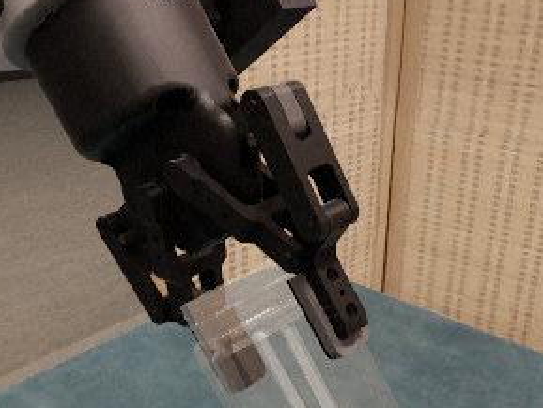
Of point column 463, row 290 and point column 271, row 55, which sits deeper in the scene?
point column 463, row 290
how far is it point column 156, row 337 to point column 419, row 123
~58.5 centimeters
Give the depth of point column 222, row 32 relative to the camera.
~34.1 centimeters
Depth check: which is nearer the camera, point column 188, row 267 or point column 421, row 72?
point column 188, row 267
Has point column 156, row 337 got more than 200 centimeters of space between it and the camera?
no
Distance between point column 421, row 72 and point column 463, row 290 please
~37.6 centimeters
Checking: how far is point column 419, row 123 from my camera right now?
~112.4 centimeters
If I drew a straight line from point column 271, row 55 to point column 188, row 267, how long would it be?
~64.7 centimeters
